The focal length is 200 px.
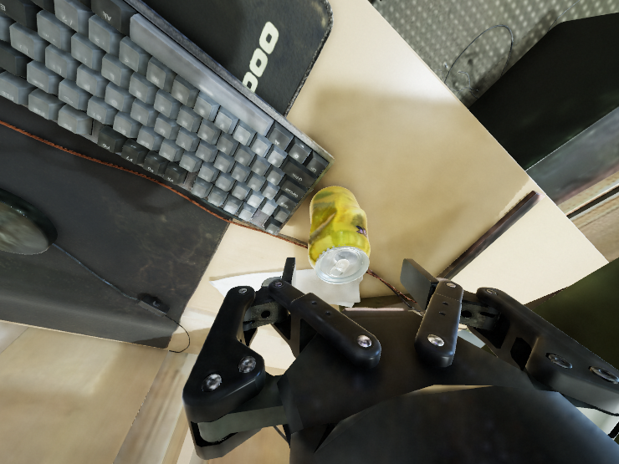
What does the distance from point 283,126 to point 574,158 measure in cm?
85.7

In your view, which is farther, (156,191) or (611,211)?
(611,211)

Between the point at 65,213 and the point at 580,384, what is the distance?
50.3cm

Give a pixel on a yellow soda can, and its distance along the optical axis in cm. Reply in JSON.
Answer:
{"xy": [343, 250], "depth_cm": 18.3}

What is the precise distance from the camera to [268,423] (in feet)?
0.201

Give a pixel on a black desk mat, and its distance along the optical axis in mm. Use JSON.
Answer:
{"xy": [124, 250], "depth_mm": 341}

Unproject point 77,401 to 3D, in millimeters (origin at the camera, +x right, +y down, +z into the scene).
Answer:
(-519, 382, 444)

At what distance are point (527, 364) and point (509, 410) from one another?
0.217ft

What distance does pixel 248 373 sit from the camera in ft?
0.202

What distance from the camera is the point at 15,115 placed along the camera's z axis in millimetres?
215

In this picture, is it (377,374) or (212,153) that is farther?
(212,153)

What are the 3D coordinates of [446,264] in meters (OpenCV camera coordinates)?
(0.265, 0.064, 0.369)

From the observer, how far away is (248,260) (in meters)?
0.362

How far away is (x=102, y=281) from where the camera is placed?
1.278ft

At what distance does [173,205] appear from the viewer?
0.283 meters

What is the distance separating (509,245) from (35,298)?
0.883 meters

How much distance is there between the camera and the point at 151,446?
476mm

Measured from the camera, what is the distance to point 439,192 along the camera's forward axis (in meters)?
0.272

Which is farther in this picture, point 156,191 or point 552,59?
point 552,59
